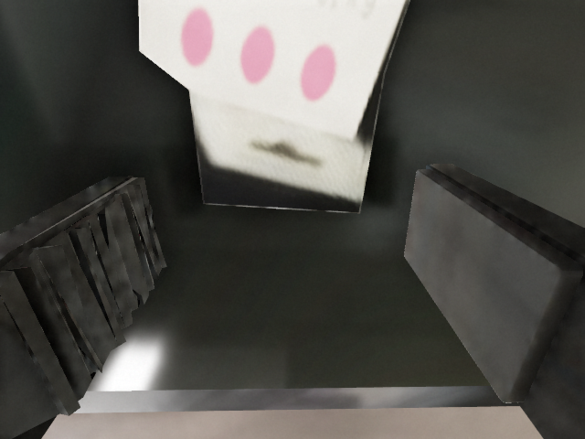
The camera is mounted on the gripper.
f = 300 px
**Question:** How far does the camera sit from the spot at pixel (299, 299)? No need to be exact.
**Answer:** Approx. 5 inches

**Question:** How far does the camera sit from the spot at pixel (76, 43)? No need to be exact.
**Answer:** Approx. 3 inches

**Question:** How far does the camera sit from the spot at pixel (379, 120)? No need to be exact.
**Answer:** Approx. 4 inches

